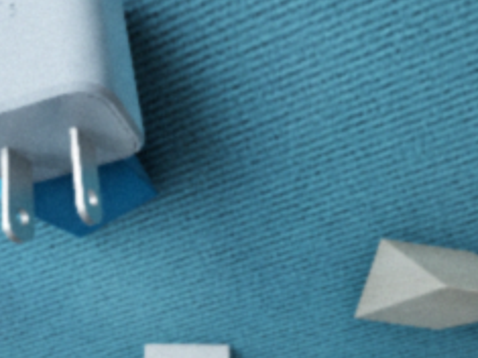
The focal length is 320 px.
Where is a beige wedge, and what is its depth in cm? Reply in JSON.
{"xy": [407, 269], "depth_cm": 8.4}
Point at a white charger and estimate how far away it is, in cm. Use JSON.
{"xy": [57, 3], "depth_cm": 5.1}
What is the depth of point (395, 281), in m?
0.088
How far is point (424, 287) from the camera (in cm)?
7.7
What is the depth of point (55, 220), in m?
0.089
